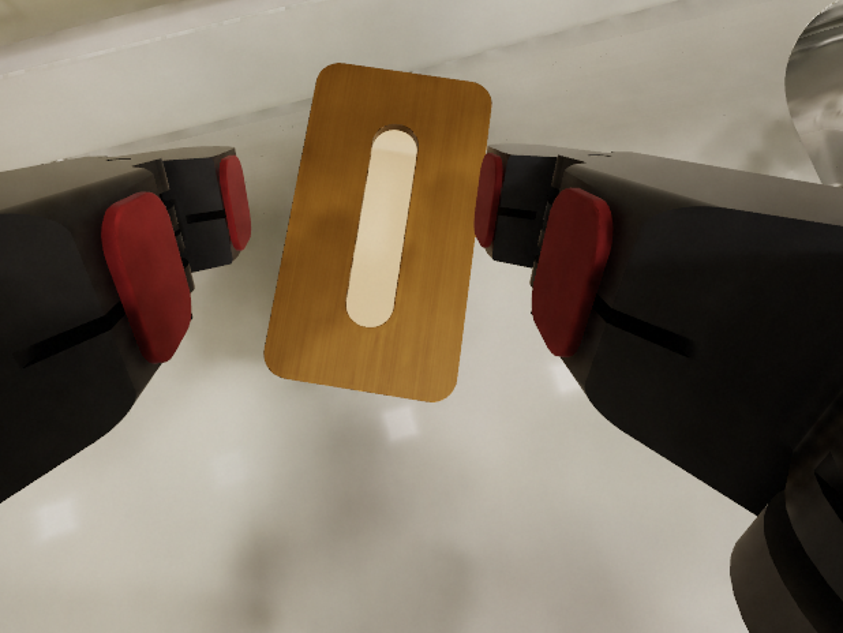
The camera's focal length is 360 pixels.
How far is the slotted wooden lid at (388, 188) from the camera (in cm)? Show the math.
Real size ≈ 22.0 cm
Edge pixels: (356, 389), (408, 72)
Apparent size = √((408 − 356)² + (389 − 72)²) = 321 px
Depth = focal length × real size ÷ apparent size = 360 × 22.0 ÷ 321 = 24.7 cm
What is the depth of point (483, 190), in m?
0.14
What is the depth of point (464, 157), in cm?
24.4
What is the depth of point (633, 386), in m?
0.06
